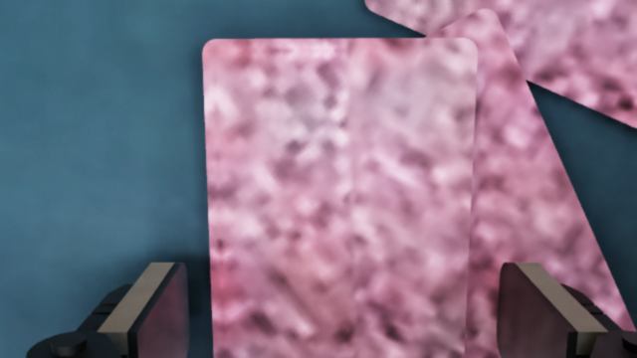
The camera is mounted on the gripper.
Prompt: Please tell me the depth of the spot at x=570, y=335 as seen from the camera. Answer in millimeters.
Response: 102 millimeters.

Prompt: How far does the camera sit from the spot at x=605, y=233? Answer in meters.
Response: 0.145 meters.

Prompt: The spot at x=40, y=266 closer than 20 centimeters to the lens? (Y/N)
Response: Y.

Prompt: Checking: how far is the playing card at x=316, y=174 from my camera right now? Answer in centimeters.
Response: 13.5 centimeters.

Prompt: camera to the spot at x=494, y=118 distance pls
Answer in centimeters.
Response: 13.4 centimeters.

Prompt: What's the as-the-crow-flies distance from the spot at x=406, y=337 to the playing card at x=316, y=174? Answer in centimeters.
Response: 4.3 centimeters.

